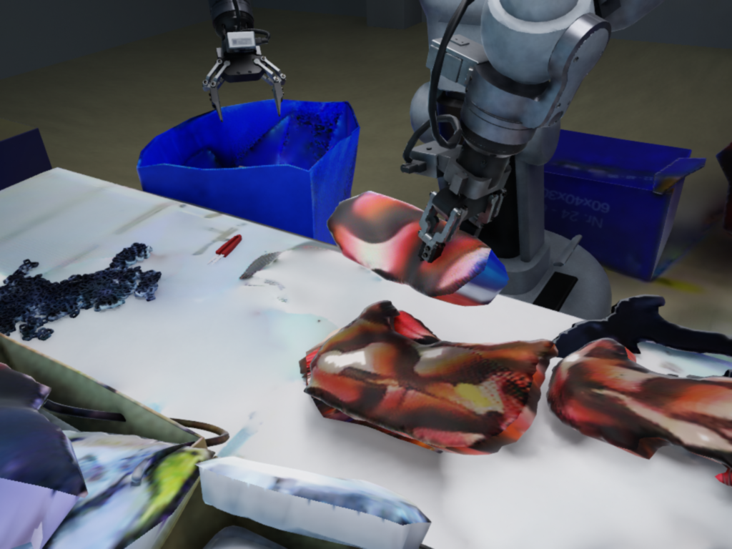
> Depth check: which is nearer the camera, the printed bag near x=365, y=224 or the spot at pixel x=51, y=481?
That's the spot at pixel x=51, y=481.
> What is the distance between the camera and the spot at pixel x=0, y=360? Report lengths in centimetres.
The camera is 68.6 cm from the spot at pixel x=0, y=360.
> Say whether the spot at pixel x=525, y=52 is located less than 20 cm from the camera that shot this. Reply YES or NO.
NO.
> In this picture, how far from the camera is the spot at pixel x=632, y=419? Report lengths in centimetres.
It's roughly 70.1 cm from the lens.
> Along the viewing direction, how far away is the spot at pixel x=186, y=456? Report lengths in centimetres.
The spot at pixel x=186, y=456 sits about 50.7 cm away.
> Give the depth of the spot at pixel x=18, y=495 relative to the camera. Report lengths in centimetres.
42.6 cm from the camera.
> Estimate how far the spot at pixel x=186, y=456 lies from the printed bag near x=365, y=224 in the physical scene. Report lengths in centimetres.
36.6 cm
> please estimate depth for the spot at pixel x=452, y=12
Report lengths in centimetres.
The spot at pixel x=452, y=12 sits about 102.6 cm away.
